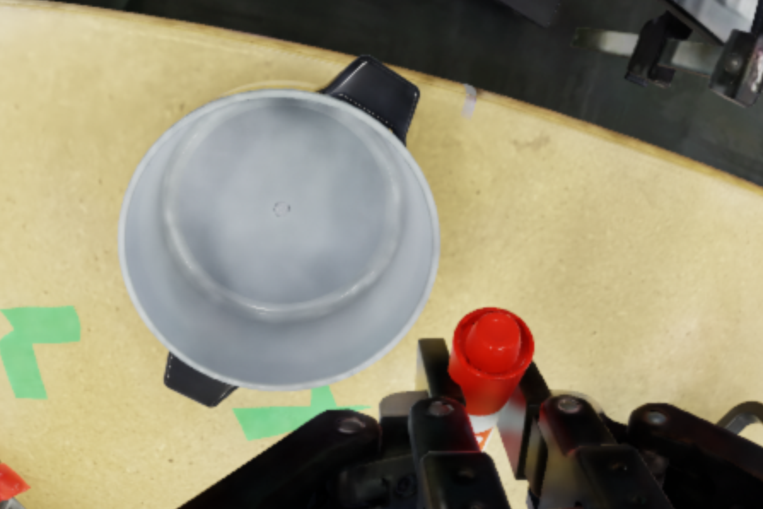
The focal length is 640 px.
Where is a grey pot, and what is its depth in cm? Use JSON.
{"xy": [258, 231], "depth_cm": 29.3}
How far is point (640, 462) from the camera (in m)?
0.098
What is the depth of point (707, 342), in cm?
35.2
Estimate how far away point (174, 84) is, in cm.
26.5
